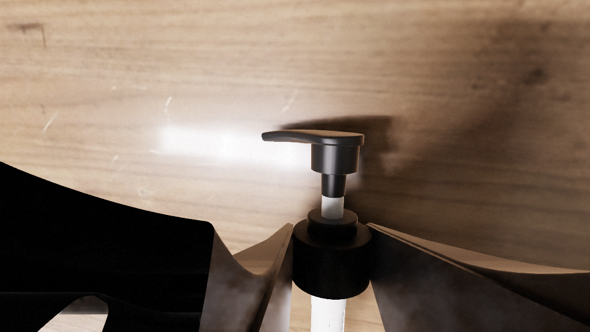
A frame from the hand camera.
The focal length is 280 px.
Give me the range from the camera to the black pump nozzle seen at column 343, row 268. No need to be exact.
Depth: 9 cm.
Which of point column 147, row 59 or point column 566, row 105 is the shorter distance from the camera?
That would be point column 566, row 105.
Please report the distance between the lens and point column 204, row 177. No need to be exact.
It's about 14 cm away.
